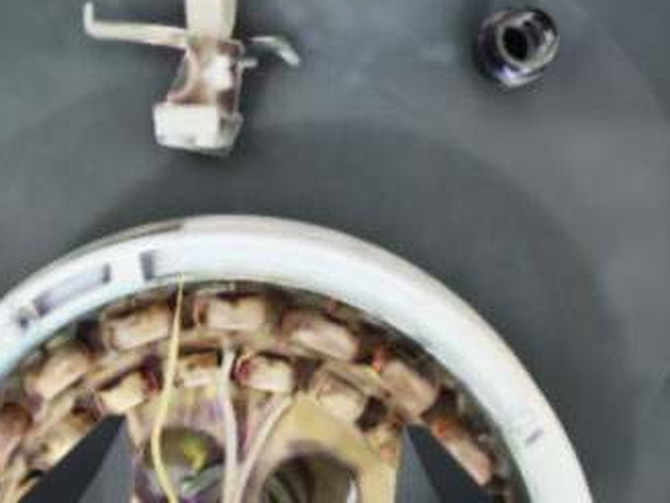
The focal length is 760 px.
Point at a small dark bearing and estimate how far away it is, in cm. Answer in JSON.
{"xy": [540, 23], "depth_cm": 23.1}
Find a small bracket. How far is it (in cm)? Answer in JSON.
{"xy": [182, 123], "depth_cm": 22.6}
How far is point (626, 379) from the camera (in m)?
0.25
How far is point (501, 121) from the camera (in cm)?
24.8
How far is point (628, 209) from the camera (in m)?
0.25
